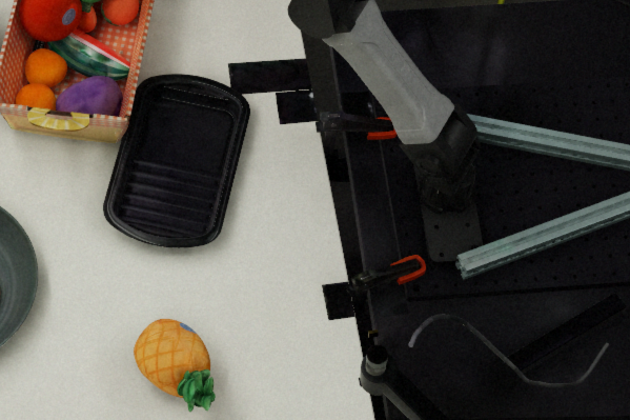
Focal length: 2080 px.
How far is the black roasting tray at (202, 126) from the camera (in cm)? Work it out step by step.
Actual span ≈ 15.3 cm
Opposite edges: (120, 146), (234, 175)
Span in the image = √((234 - 120)² + (175 - 146)²) = 118 px
Depth = focal length · actual span / span in the image = 2080 · 15.3 / 118 = 269.7 cm
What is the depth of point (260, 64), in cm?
280.1
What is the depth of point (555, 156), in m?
2.72
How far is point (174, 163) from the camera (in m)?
2.71
